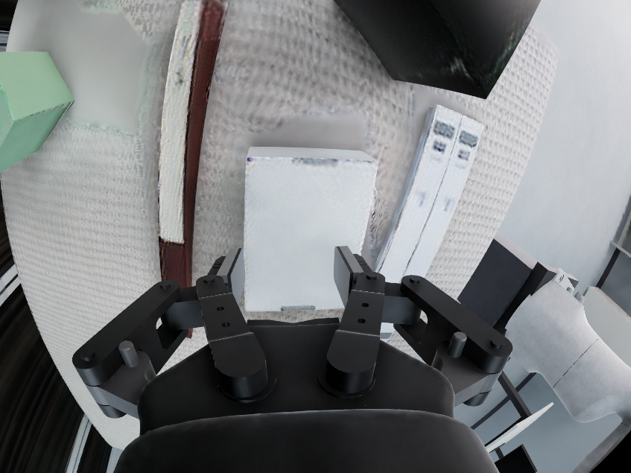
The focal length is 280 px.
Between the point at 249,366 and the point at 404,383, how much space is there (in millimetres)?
39

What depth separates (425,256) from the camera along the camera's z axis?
0.267 metres

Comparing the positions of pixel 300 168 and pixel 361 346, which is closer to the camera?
pixel 361 346

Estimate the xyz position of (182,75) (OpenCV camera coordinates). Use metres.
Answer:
(-0.088, -0.107, 0.146)

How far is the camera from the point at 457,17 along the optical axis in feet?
0.286

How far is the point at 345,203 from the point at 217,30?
159 mm

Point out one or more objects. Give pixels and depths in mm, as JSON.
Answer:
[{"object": "dark red folding fan", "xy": [181, 170], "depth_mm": 182}, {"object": "long white slab", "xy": [458, 135], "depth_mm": 210}, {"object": "green block", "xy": [27, 103], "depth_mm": 99}, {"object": "black box", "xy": [429, 15], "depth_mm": 91}]

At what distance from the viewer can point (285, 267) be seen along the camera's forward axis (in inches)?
8.37

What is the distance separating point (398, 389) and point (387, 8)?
0.574 ft

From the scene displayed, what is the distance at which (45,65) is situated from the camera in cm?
11.4

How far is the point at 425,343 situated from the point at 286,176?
0.431 feet

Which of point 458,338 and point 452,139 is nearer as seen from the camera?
point 458,338

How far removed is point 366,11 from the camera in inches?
5.26

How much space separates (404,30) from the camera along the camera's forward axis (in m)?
0.120

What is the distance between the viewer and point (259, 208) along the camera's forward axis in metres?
0.185

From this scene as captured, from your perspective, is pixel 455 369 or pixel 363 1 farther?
pixel 363 1

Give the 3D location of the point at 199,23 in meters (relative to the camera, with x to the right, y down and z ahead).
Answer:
(-0.074, -0.138, 0.130)

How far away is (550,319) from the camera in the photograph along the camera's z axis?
1.007 feet
